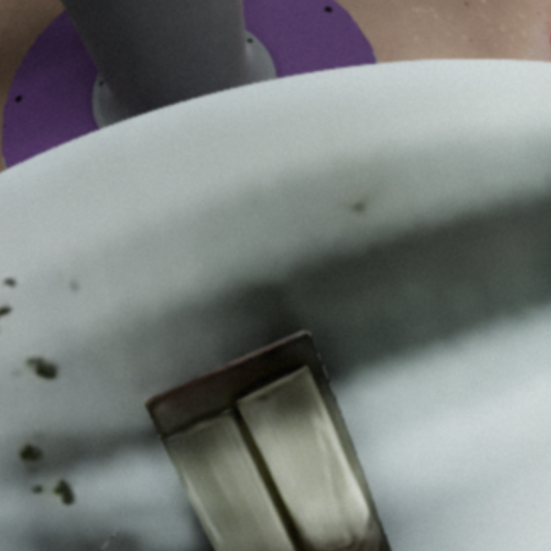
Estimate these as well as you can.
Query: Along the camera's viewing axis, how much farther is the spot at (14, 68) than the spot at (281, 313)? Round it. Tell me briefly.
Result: About 76 cm.
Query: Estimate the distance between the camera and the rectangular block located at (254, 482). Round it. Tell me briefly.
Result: I'd estimate 9 cm.
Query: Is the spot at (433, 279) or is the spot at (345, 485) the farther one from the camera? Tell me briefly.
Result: It's the spot at (433, 279).
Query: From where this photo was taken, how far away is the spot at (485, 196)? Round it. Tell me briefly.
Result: That's 12 cm.
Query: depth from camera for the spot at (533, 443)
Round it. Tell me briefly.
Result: Estimated at 11 cm.
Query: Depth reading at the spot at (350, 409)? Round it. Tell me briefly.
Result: It's 11 cm away.
